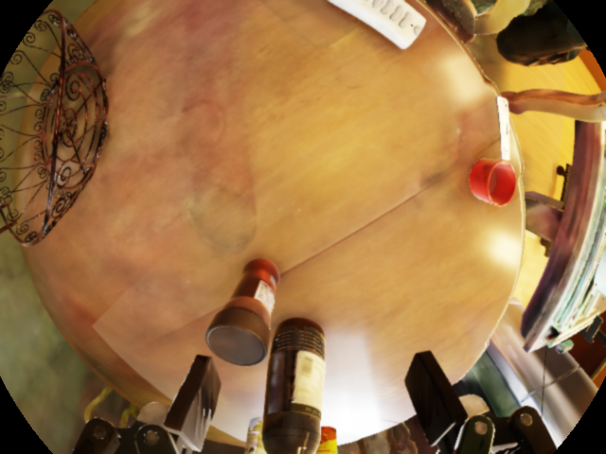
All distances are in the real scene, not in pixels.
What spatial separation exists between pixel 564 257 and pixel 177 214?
0.752m

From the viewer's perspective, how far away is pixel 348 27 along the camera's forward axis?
173 mm

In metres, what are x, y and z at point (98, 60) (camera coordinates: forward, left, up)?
(0.173, 0.286, 0.234)

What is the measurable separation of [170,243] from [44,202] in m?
0.344

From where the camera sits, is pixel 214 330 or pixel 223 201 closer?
pixel 214 330

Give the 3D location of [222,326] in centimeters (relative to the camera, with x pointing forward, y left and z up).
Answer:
(14.7, 5.6, -7.1)

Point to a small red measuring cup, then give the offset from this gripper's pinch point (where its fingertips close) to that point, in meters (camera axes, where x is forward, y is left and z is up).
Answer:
[492, 187], offset (0.121, -0.228, 0.107)

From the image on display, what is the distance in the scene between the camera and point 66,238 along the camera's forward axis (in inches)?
10.50

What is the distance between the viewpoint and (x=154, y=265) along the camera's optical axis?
270 millimetres

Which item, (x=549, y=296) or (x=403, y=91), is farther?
(x=549, y=296)

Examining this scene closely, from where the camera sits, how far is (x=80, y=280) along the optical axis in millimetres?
295

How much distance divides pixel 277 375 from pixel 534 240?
1787 millimetres

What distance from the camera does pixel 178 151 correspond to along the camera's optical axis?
0.221 metres

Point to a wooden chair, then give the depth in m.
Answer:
(534, 101), 0.199 m

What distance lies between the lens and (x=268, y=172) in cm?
22.7

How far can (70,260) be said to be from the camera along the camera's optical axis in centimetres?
28.2

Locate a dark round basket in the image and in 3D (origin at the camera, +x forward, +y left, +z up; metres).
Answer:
(49,198), at (0.122, 0.235, 0.027)

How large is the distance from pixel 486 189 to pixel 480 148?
58mm

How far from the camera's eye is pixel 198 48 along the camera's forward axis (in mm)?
182

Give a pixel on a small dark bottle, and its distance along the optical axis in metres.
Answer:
(255,286), 0.202 metres

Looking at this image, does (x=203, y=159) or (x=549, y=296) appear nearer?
(x=203, y=159)
